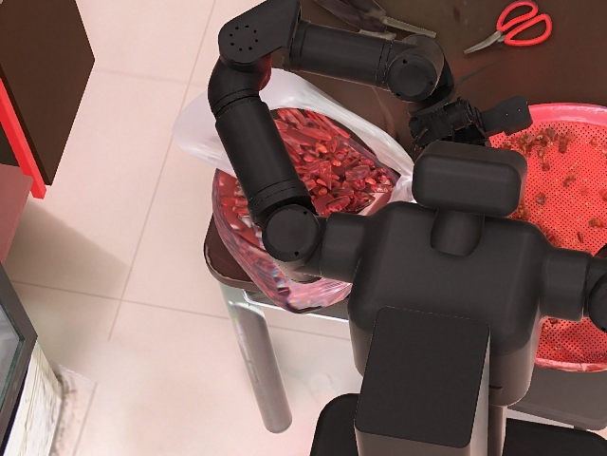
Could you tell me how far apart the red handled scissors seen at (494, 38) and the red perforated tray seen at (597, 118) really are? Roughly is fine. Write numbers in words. Twenty-seven centimetres
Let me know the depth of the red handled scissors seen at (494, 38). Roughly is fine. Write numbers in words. Three hundred twelve centimetres
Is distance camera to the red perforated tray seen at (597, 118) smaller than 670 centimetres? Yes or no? Yes
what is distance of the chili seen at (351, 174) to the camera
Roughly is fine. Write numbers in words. Two hundred eighty-six centimetres
